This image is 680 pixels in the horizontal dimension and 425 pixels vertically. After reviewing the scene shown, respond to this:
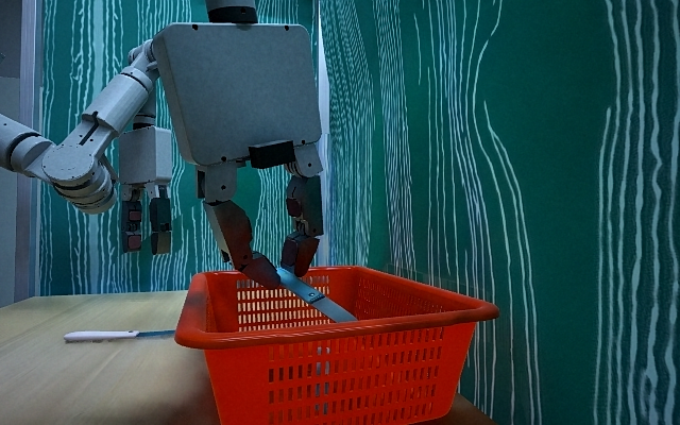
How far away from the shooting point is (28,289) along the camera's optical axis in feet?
2.931

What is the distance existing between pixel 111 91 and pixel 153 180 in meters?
0.195

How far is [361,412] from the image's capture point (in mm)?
293

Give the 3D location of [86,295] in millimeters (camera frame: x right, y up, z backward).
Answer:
(-619, -204, -894)

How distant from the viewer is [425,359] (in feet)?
1.003

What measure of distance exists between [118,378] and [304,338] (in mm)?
305

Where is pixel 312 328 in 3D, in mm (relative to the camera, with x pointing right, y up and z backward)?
(-19, -80, -252)

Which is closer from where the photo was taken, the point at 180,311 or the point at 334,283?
the point at 334,283

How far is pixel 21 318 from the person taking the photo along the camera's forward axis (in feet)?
2.244

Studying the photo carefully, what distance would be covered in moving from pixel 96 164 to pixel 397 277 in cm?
61.7

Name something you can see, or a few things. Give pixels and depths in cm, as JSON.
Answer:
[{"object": "pale handled knife", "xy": [84, 335], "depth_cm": 54.5}, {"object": "light blue handled knife", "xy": [291, 282], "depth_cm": 43.1}, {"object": "red plastic basket", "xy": [390, 367], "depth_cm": 29.5}]

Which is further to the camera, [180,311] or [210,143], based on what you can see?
[180,311]

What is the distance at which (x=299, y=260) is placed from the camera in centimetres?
44.8

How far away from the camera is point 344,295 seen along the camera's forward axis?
1.977 feet

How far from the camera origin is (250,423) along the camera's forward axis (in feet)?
0.862

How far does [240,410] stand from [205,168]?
218 millimetres

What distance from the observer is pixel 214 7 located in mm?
344

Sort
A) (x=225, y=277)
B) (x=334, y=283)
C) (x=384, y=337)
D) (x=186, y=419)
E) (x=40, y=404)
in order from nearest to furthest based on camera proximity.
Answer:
(x=384, y=337) → (x=186, y=419) → (x=40, y=404) → (x=225, y=277) → (x=334, y=283)
